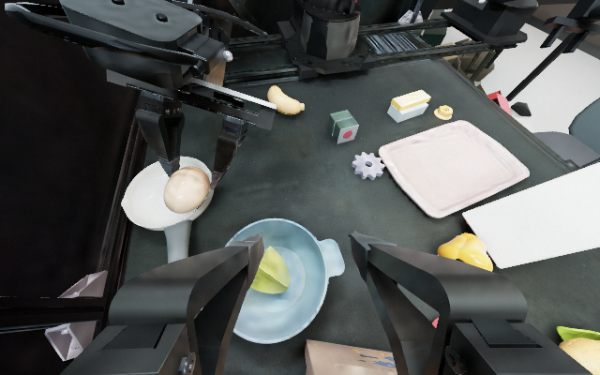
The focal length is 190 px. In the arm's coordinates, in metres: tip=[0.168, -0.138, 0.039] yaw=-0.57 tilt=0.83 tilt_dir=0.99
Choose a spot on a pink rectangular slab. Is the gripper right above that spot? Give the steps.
Pink rectangular slab: at (460, 176)
Going straight down, the gripper lands at: (301, 268)
Offset right in the image ≈ 0.271 m
Offset up in the image ≈ 0.148 m
Image right, in the arm's axes = (cos(yaw), sin(yaw)) = (cos(-0.57), sin(-0.57)) = (0.842, -0.540)
Image up, in the arm's axes = (-sin(yaw), cos(yaw)) = (0.540, 0.842)
Move = offset right * image right + offset up * image up = 0.271 * (0.842, -0.540) + 0.148 * (0.540, 0.842) = (0.308, -0.022) m
New position = tip + move = (0.168, -0.138) + (0.308, -0.022) = (0.476, -0.160) m
Length of the move = sqrt(0.308^2 + (-0.022)^2) = 0.309 m
Lined up (within 0.02 m)? 0.309 >= 0.02, so no
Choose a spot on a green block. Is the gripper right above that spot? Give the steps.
Green block: at (344, 135)
Going straight down, the gripper lands at: (301, 268)
Offset right in the image ≈ 0.077 m
Offset up in the image ≈ 0.223 m
Image right, in the arm's axes = (cos(yaw), sin(yaw)) = (cos(-0.57), sin(-0.57)) = (0.842, -0.540)
Image up, in the arm's axes = (-sin(yaw), cos(yaw)) = (0.540, 0.842)
Move = offset right * image right + offset up * image up = 0.077 * (0.842, -0.540) + 0.223 * (0.540, 0.842) = (0.185, 0.146) m
New position = tip + move = (0.168, -0.138) + (0.185, 0.146) = (0.353, 0.008) m
Length of the move = sqrt(0.185^2 + 0.146^2) = 0.236 m
Lined up (within 0.02 m)? 0.236 >= 0.02, so no
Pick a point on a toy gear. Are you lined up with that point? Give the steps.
Toy gear: at (361, 162)
Going straight down, the gripper lands at: (301, 268)
Offset right in the image ≈ 0.102 m
Offset up in the image ≈ 0.169 m
Image right, in the arm's axes = (cos(yaw), sin(yaw)) = (cos(-0.57), sin(-0.57)) = (0.842, -0.540)
Image up, in the arm's axes = (-sin(yaw), cos(yaw)) = (0.540, 0.842)
Move = offset right * image right + offset up * image up = 0.102 * (0.842, -0.540) + 0.169 * (0.540, 0.842) = (0.177, 0.087) m
New position = tip + move = (0.168, -0.138) + (0.177, 0.087) = (0.345, -0.051) m
Length of the move = sqrt(0.177^2 + 0.087^2) = 0.197 m
Lined up (within 0.02 m)? 0.197 >= 0.02, so no
